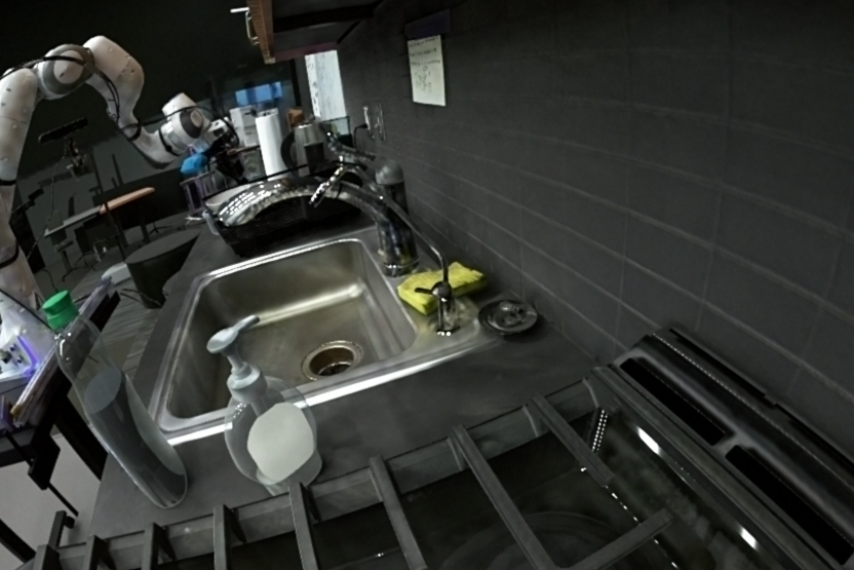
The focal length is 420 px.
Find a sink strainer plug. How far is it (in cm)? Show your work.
Pixel: (503, 313)
Opposite edges: (477, 317), (536, 317)
Apparent size = 536 − 477 = 59 px
Actual size ≈ 7.7 cm
Depth = focal length × actual size ÷ apparent size = 420 × 7.7 ÷ 59 = 54.8 cm
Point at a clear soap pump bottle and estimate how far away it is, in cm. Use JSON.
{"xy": [281, 424], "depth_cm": 31.8}
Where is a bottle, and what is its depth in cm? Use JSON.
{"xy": [110, 393], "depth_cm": 26.5}
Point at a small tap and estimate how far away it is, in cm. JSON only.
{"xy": [444, 301], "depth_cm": 53.3}
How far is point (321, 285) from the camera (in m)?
0.923
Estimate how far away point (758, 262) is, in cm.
24.1
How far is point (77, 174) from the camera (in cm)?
87.3
